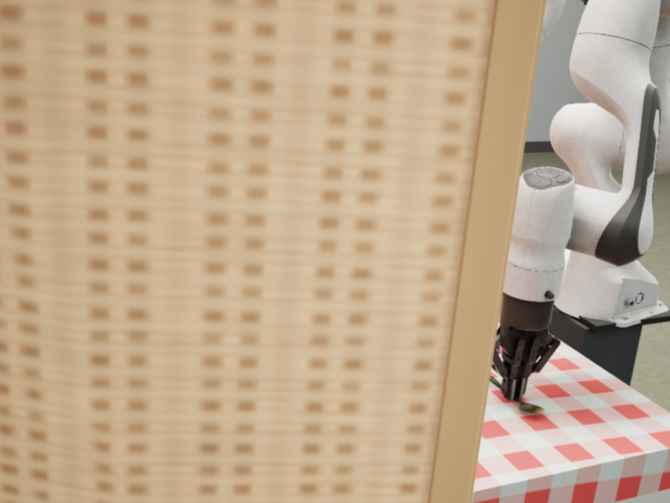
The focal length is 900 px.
Query: Please compute the straight-line distance between the spot at pixel (499,389) and the spot at pixel (138,412). In mm, please. Digits only.
Result: 866
Query: Please compute the straight-line distance between the spot at pixel (231,491) and the spot at pixel (585,430). In mm, please. Digits only.
Result: 777
Query: Please compute the straight-line distance between the spot at pixel (430,237) and the spot at pixel (343,39). In mm, please. Digits only.
Result: 142
Query: distance from camera to the spot at pixel (430,397)? In mm, please. Digits only.
Result: 637
Query: What's the distance from my viewpoint to the spot at pixel (499,389)? In mm, please. Digits only.
Result: 1383
Query: How far is the spot at pixel (138,412) from where the picture was taken? In mm, please. Digits only.
Result: 615
Query: Estimate depth: the spot at pixel (430,237). In mm, please. Digits only.
Result: 595
Query: Okay, the spot at pixel (585,430) versus the spot at pixel (231,491): which one's closer to the camera?
Result: spot at pixel (231,491)
